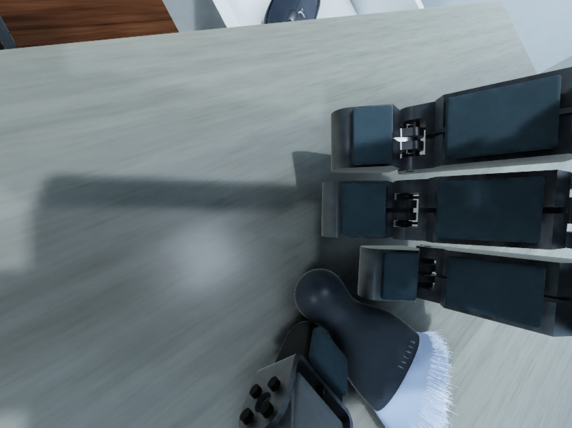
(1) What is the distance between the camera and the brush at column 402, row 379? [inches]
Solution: 4.6
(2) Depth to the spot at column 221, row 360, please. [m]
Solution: 0.101
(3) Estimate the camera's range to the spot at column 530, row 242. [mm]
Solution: 86
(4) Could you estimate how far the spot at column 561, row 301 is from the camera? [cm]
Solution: 8.8
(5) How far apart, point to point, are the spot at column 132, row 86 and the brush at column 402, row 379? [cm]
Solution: 18.4
